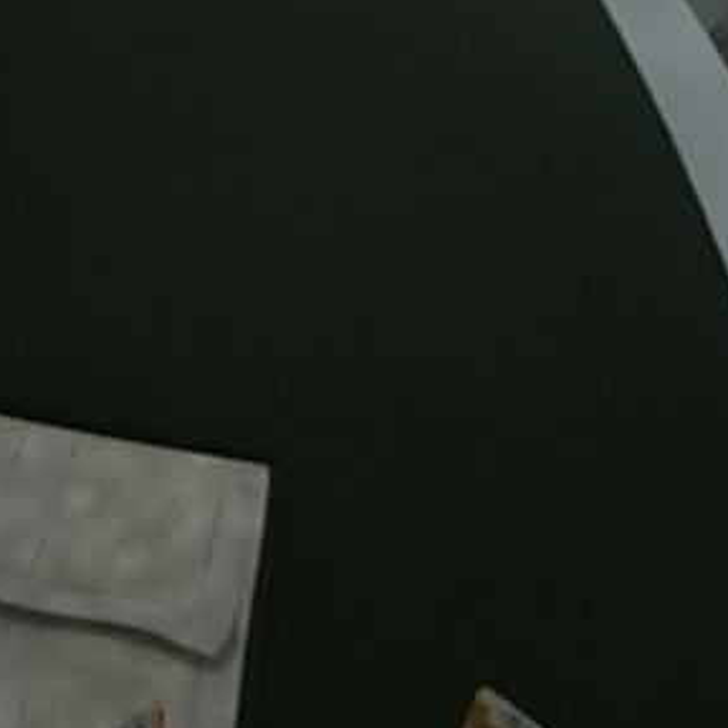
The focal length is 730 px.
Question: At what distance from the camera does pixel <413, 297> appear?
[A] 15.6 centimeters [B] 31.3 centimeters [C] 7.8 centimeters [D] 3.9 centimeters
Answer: [B]

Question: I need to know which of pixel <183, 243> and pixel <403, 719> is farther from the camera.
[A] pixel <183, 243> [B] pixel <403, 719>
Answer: [A]

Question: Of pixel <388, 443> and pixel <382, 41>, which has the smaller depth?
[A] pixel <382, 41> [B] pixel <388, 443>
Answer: [B]

